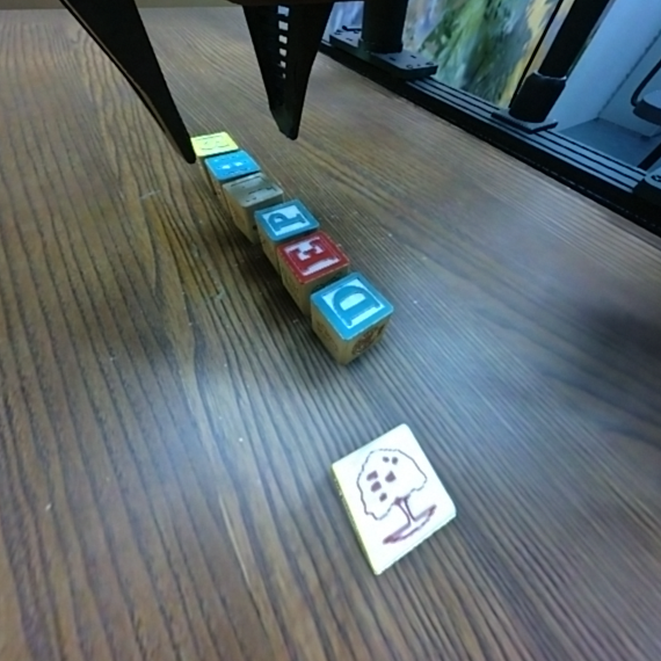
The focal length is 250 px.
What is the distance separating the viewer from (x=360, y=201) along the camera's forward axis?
0.21 metres

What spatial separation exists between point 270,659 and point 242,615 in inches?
0.56

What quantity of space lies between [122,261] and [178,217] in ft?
0.17

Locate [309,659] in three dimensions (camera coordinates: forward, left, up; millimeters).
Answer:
(89, 6, -102)

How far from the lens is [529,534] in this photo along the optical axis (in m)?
0.10

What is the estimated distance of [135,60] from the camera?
8.0cm

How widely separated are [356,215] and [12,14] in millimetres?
834

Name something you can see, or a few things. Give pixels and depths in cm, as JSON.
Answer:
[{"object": "cube", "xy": [365, 317], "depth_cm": 11.5}]

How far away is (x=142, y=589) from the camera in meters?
0.10

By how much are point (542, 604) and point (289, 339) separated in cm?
14.4

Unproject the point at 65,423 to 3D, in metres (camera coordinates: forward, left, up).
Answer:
(0.121, 0.116, -0.039)

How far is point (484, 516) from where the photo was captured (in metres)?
0.10

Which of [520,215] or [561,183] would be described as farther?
[561,183]

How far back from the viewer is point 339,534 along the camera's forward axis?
0.10 m

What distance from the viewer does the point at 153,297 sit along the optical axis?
0.508 feet

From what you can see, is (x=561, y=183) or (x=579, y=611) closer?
(x=579, y=611)

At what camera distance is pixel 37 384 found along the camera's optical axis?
0.425ft

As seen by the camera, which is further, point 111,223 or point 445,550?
point 111,223
